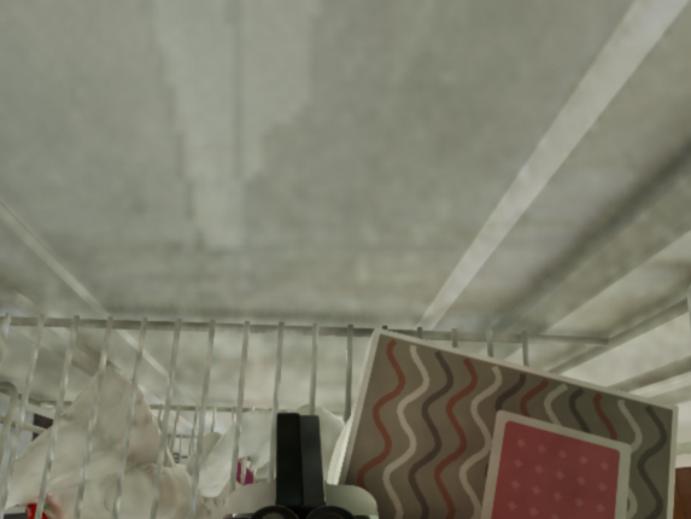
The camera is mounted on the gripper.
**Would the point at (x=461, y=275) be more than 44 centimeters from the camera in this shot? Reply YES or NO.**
NO

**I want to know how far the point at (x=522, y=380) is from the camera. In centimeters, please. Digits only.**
16.5

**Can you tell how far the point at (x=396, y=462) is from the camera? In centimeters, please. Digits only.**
15.1

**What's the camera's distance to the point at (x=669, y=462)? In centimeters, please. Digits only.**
15.9

